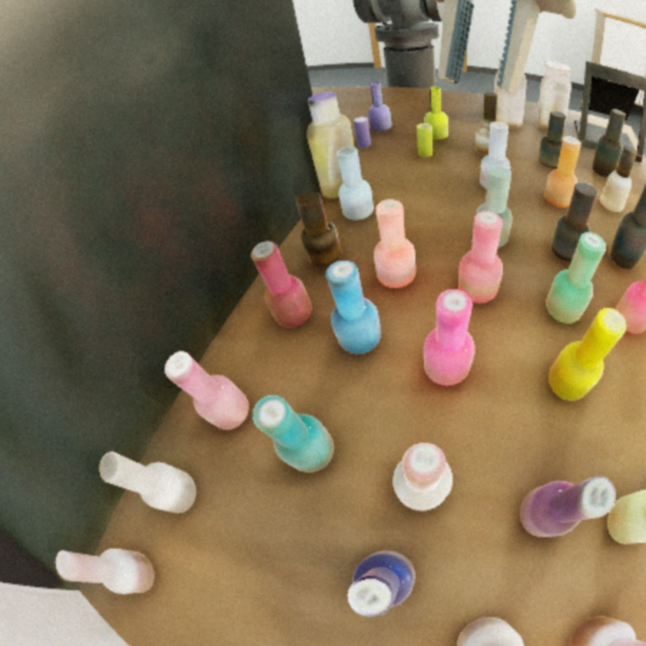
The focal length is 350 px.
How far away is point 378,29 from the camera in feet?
1.595

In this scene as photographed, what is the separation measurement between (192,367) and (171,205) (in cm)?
10.1

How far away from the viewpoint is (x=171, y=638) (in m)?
0.149

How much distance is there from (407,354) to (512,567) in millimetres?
150

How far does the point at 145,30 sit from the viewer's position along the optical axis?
5.12 inches

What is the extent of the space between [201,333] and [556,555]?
27.7cm

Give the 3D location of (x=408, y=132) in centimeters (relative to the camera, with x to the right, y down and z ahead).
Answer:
(10.6, -24.7, 40.0)

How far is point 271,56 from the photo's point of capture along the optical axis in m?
0.219

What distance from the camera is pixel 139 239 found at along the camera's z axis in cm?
18.8

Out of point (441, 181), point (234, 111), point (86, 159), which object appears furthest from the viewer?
point (441, 181)

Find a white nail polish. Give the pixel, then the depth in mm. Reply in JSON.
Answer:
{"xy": [476, 645], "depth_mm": 100}

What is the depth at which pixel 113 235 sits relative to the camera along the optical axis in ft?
0.563

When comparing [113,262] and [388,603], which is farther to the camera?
[113,262]

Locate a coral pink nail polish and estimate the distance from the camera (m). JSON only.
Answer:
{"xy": [394, 262], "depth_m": 0.238}

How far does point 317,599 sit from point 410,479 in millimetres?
106

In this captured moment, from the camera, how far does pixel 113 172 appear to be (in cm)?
15.7

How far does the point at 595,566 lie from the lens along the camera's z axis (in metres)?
0.119

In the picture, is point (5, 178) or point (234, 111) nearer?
point (5, 178)

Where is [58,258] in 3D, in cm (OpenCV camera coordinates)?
(-13.7, -3.0, 14.4)

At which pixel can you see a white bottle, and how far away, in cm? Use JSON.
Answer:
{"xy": [550, 86], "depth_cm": 30.0}
